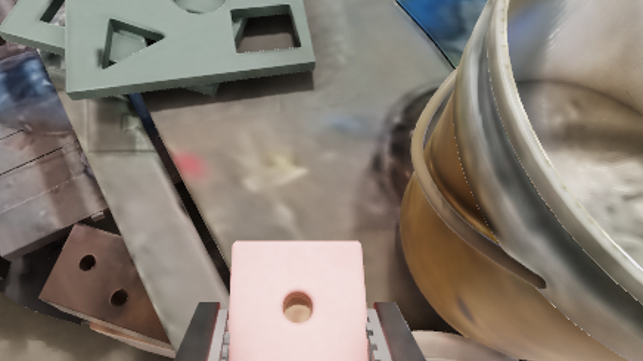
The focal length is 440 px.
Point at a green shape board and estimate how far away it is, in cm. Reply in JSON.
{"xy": [198, 43], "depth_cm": 22.0}
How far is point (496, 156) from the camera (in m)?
0.093
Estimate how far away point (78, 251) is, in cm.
49.7
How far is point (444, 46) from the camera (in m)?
0.247
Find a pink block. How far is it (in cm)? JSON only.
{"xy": [313, 338], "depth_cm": 9.1}
